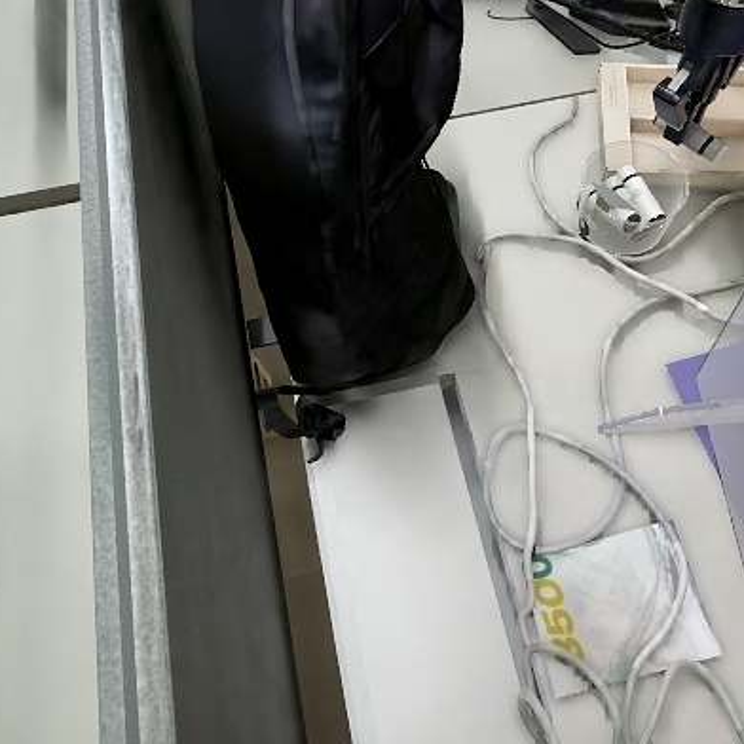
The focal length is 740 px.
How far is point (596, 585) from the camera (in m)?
0.683
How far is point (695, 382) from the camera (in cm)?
77.0
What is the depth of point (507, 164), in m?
0.919
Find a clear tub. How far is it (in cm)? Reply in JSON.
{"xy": [667, 175], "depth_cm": 84.2}
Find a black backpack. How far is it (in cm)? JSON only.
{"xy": [344, 249], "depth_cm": 57.1}
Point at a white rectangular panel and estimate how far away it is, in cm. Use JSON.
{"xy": [388, 502], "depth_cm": 73.1}
